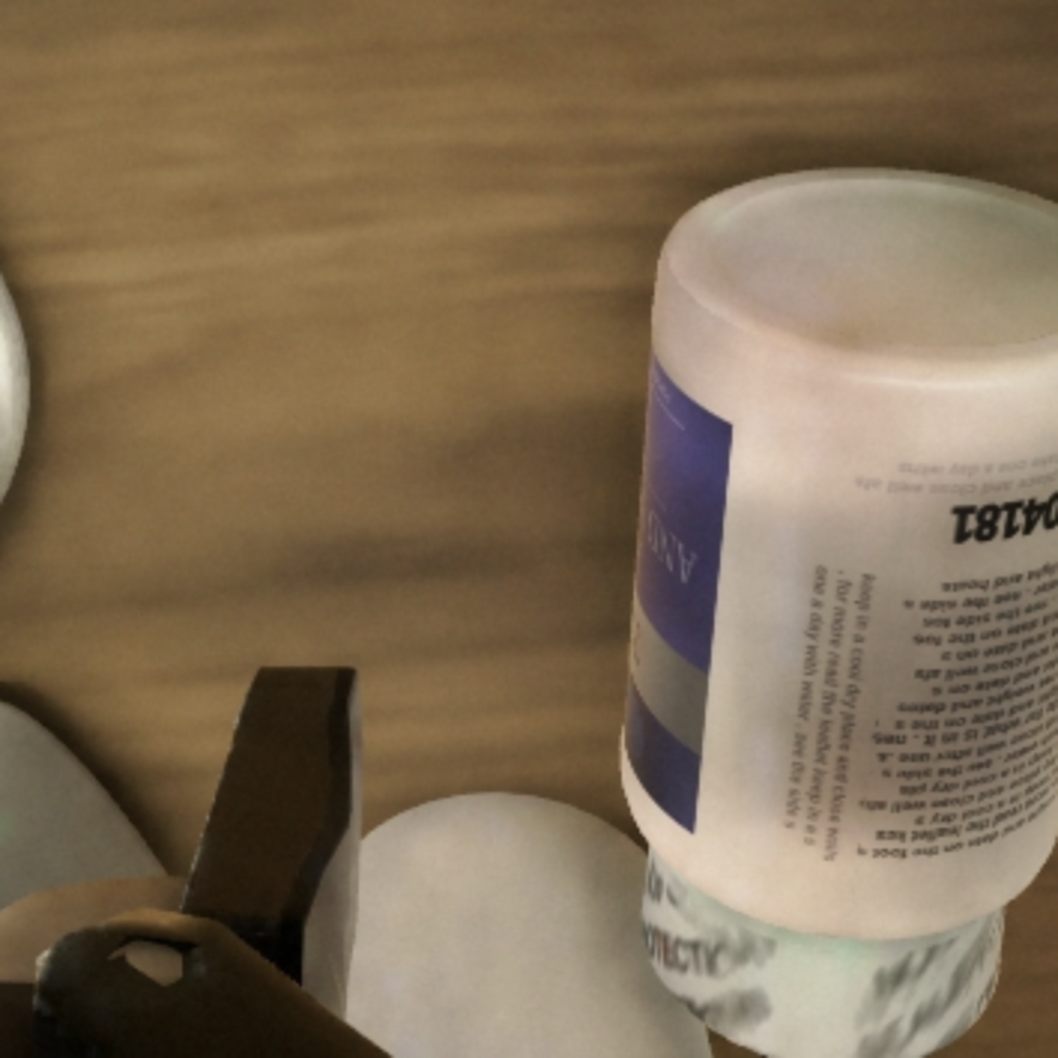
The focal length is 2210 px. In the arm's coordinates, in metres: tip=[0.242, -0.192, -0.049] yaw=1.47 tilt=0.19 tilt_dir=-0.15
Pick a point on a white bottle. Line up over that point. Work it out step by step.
White bottle: at (892, 404)
Spot straight below the gripper: (875, 524)
Error right in the image ≈ 0.000 m
Error up in the image ≈ 0.012 m
Image right, in the arm's axes = (cos(yaw), sin(yaw)) = (cos(1.47), sin(1.47)) = (0.101, 0.995)
Image up, in the arm's axes = (-sin(yaw), cos(yaw)) = (-0.995, 0.101)
Move = error right × image right + error up × image up = 0.000 × (0.101, 0.995) + 0.012 × (-0.995, 0.101) = (-0.012, 0.001) m
Goal = tip + move = (0.242, -0.192) + (-0.012, 0.001) = (0.230, -0.191) m
Distance to move = √((-0.012)² + 0.001²) = 0.012 m
Lined up to begin with (within 0.02 m)? 0.012 < 0.02, so yes
